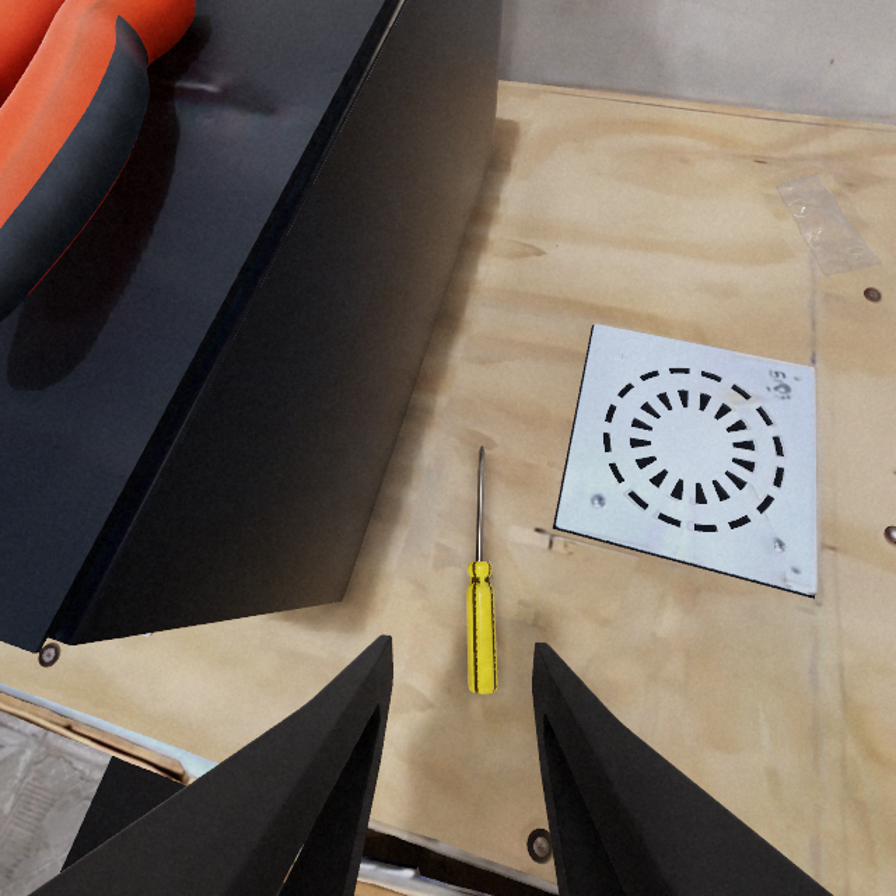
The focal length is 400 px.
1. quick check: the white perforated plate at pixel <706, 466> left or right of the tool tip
Right
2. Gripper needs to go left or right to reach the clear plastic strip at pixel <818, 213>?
Right
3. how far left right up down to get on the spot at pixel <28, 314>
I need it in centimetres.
10.9 cm left, 8.4 cm up
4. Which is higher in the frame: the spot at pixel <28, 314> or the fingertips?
The spot at pixel <28, 314>
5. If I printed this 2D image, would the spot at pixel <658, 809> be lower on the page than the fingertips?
Yes
